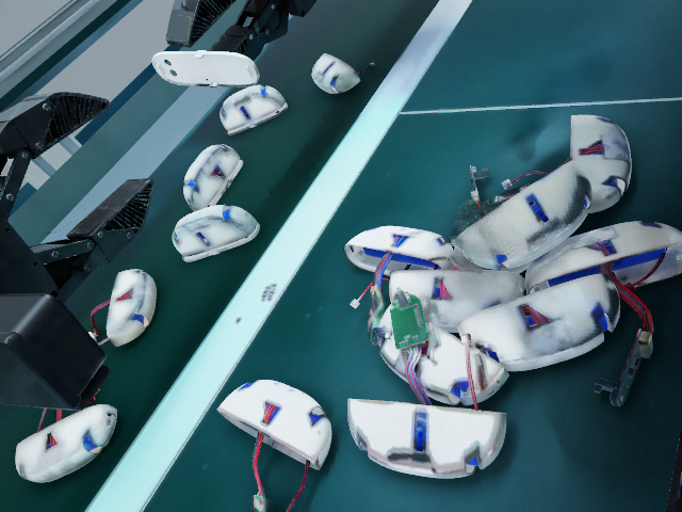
> If I'm looking through this camera, how far away is the heaped white shell at (651, 249)? Round it.
11 in.
> Tell me: the point at (299, 238) or the white cover at (210, 69), which is nearer the camera?
The white cover at (210, 69).
> Find the depth of the white strip at (253, 305). Round it.
18 in.
> How far from the camera would you say the point at (320, 115) is? Round it.
25 in.
> What's the range from the camera to the point at (568, 268)? Round it.
12 in.
> Depth check: is the point at (148, 192) in front of the point at (489, 373) from the camera's point of view?
No.
